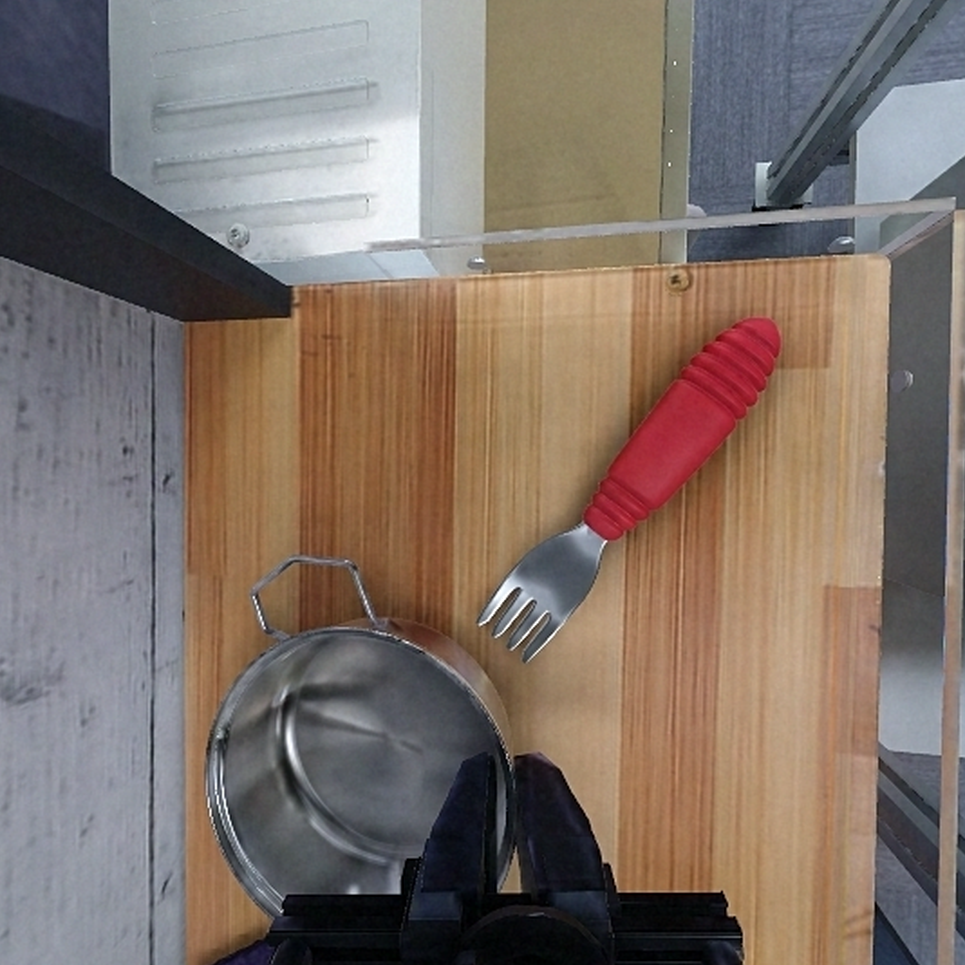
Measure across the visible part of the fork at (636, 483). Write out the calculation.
True size ~ 12.4 cm
Edges: (522, 618), (774, 321)
Size in pixels = sqrt((774 - 522)**2 + (618 - 321)**2) = 390 px
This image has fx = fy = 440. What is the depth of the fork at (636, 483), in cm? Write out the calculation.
Depth = focal length * true size / size in pixels = 440 * 12.4 / 390 = 14.0 cm
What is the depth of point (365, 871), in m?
0.16
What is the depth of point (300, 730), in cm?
17.0
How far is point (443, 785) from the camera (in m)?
0.16
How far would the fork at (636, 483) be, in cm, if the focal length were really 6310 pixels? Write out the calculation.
Depth = focal length * true size / size in pixels = 6310 * 12.4 / 390 = 200.6 cm
